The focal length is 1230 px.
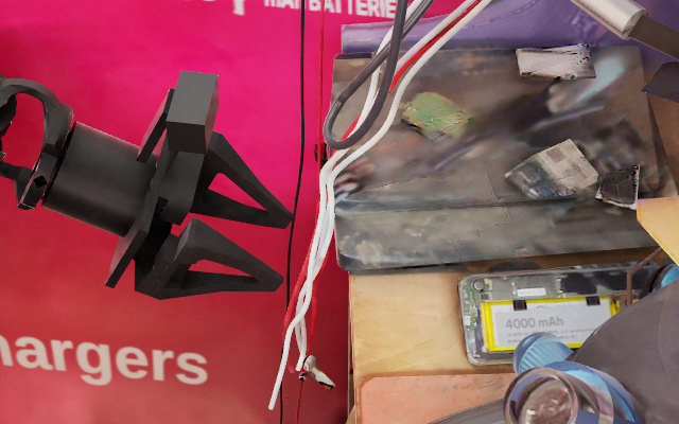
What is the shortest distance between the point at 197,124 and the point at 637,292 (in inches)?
14.67

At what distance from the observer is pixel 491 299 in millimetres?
884

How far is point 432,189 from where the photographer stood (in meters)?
0.91

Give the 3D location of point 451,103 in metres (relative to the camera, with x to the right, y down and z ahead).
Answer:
(0.089, -0.086, 0.972)

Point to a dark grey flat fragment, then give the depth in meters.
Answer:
(626, 192), 0.907 meters

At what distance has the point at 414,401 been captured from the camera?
2.735ft

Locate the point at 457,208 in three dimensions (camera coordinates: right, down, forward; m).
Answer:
(0.089, -0.003, 0.917)

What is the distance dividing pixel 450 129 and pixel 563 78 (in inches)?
4.38

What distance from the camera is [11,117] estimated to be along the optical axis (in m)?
0.73

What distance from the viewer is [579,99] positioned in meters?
0.97

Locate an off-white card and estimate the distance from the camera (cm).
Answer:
[557,58], 100.0 cm

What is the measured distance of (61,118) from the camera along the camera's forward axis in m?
0.73

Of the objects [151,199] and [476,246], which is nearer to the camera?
[151,199]

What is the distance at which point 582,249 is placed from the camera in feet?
2.99

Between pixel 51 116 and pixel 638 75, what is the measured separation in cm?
49.3

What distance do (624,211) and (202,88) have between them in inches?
14.40

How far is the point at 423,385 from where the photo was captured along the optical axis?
0.84 metres

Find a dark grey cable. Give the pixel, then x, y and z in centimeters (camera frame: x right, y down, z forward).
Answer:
(400, 33), at (3.2, -9.4, 64.7)

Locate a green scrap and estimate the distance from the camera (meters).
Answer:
(435, 124), 0.951 meters

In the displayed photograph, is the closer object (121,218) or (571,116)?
(121,218)

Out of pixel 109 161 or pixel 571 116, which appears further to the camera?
pixel 571 116
